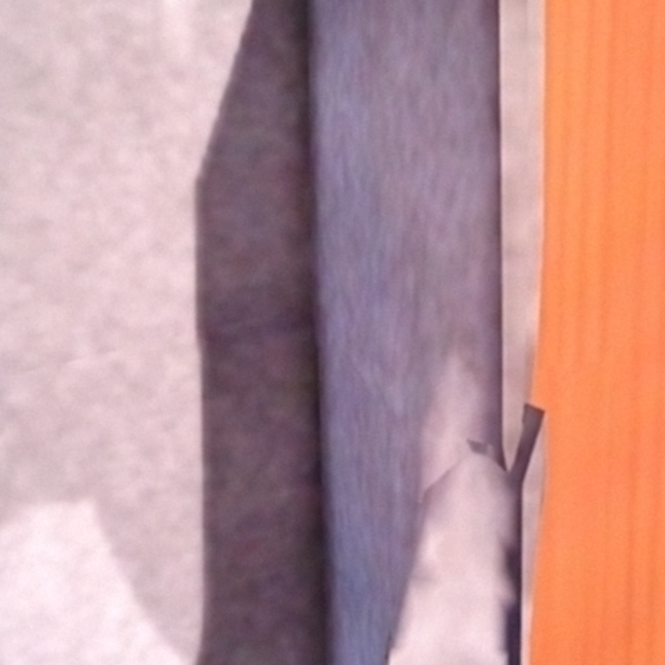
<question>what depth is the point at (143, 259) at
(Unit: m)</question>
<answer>0.164</answer>
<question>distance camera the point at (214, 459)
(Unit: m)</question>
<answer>0.171</answer>
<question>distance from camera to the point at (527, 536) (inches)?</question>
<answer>4.0</answer>
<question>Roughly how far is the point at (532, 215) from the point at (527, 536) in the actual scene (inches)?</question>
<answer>1.1</answer>
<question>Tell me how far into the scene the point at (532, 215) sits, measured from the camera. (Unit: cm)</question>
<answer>10.2</answer>
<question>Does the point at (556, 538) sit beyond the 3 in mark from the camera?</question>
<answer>yes</answer>
